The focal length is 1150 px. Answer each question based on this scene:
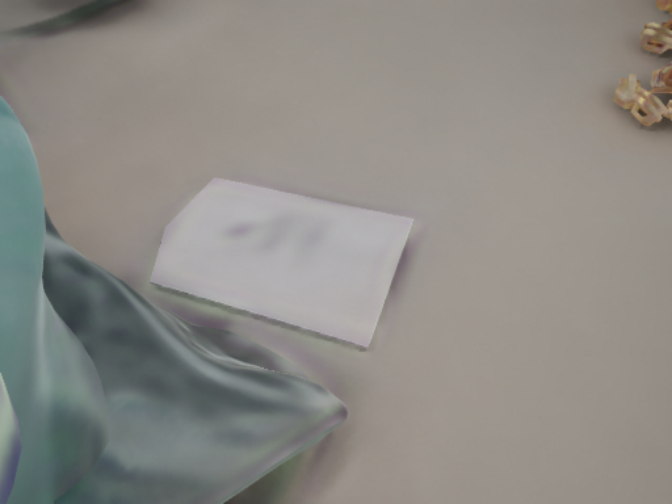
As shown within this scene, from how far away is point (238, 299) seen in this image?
31.4 centimetres

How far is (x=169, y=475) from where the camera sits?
237 millimetres

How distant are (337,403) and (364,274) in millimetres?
58

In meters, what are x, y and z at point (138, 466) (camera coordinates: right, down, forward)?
(-0.040, 0.044, 0.234)

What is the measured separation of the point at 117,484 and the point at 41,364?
0.032 metres

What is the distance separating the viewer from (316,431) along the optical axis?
26.0 centimetres

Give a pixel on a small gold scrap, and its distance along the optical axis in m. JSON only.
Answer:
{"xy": [651, 110], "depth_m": 0.381}

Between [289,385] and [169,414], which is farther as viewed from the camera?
[289,385]

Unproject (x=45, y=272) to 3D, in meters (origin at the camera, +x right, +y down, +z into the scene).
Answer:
(-0.062, 0.004, 0.246)

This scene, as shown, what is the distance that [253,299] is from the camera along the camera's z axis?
12.39 inches

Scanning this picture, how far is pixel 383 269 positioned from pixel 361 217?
0.076 ft

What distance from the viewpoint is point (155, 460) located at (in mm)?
237

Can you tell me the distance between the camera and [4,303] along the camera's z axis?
19.1 centimetres

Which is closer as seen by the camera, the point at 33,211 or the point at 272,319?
the point at 33,211

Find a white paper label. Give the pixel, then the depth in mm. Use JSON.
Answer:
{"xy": [282, 267], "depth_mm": 325}

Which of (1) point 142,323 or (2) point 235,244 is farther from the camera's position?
(2) point 235,244

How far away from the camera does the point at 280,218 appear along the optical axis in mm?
340

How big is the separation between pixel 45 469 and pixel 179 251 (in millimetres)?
123

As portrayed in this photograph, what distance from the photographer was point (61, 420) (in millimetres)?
218
